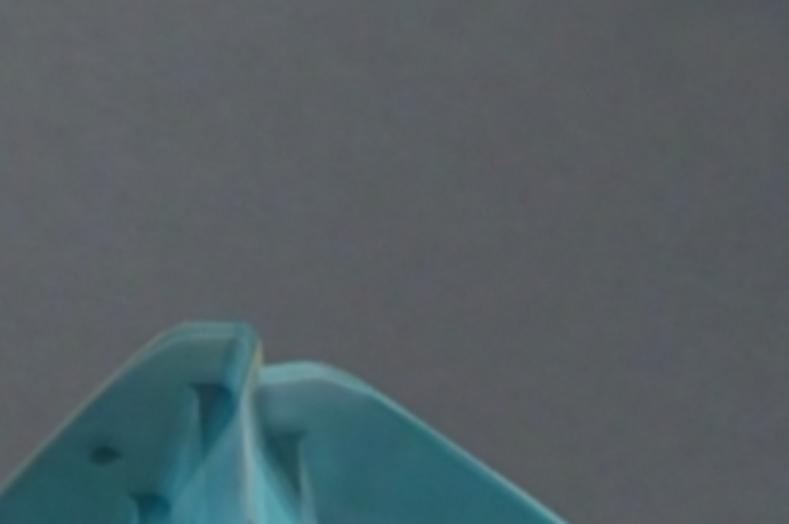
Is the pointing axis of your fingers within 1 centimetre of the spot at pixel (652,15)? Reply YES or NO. NO
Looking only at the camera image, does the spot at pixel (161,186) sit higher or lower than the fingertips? higher
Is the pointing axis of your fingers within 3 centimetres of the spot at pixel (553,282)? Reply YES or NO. NO
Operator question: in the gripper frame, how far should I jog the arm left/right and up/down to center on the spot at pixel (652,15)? 2.2 centimetres right; 1.4 centimetres down
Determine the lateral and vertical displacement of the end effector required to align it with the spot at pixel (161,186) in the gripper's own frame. 4.2 centimetres left; 5.4 centimetres down
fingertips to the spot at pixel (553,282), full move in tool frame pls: 1.4 centimetres right; 6.4 centimetres down; 9.8 centimetres forward
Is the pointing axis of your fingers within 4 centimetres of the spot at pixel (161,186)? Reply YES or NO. NO
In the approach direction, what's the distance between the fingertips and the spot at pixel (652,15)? 8.1 centimetres
